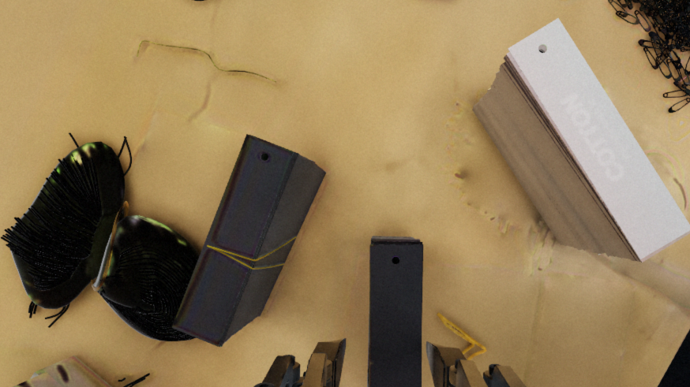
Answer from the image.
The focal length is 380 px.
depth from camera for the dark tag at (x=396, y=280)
Maybe 9.0 inches.

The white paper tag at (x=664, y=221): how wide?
Roughly 1.2 inches.

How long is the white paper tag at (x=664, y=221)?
It's 5.0 inches long.

